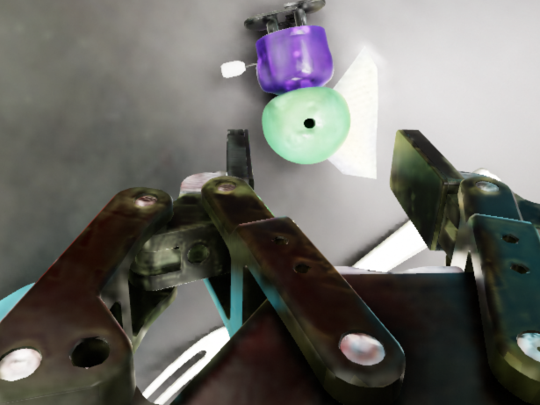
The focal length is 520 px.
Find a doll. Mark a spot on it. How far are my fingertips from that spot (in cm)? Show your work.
Where the fingertips would meet: at (319, 152), depth ≈ 17.2 cm
Doll: at (299, 72), depth ≈ 19.4 cm
Forward = object depth - fingertip depth = 19.4 - 17.2 = 2.2 cm
Right of the fingertips ≈ -0.4 cm
Down from the fingertips ≈ -2.9 cm
Straight-line distance = √(forward² + right² + down²) = √(2.2² + (-0.4)² + (-2.9)²) = 3.7 cm
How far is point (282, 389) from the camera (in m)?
0.073
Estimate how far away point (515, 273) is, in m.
0.087
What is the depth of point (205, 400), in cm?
7.1
